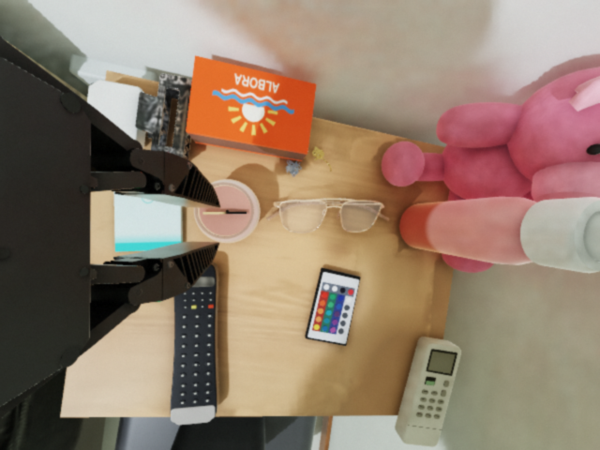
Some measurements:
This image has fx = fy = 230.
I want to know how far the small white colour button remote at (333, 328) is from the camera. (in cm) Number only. 29.9
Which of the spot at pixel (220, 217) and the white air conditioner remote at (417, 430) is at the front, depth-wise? spot at pixel (220, 217)
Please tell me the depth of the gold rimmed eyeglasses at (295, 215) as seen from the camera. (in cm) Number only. 28.2
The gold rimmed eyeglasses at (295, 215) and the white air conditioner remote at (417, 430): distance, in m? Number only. 0.331
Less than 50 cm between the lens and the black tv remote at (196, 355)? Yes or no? yes
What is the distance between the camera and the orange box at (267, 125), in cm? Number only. 24.8
